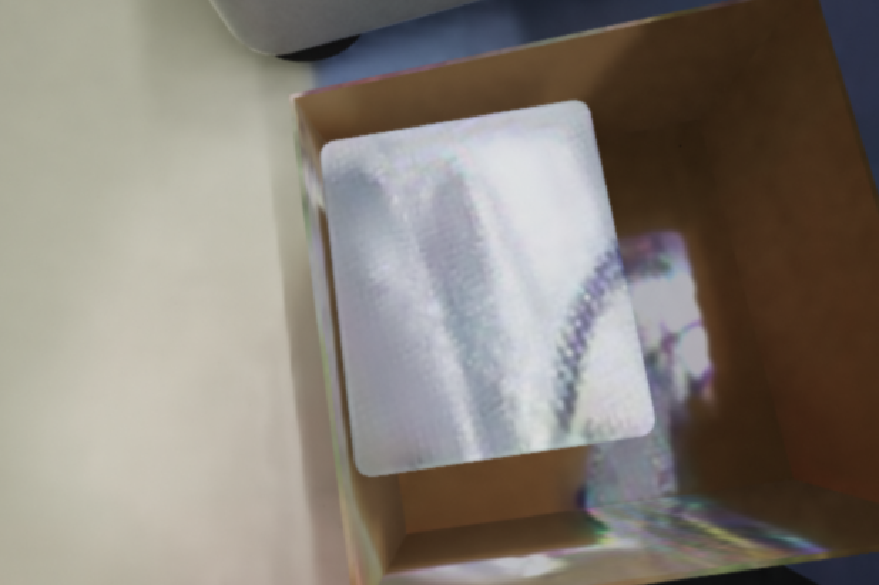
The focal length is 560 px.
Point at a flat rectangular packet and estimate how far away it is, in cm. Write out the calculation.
Location: (480, 222)
Edge pixels: (455, 119), (507, 456)
Apparent size = √((507 − 455)² + (456 − 119)²) = 341 px
Real size ≈ 24.2 cm
Distance = focal length × real size / apparent size = 560 × 24.2 / 341 = 39.7 cm
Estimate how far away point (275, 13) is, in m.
0.541
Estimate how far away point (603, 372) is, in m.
0.372
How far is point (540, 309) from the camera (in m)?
0.382
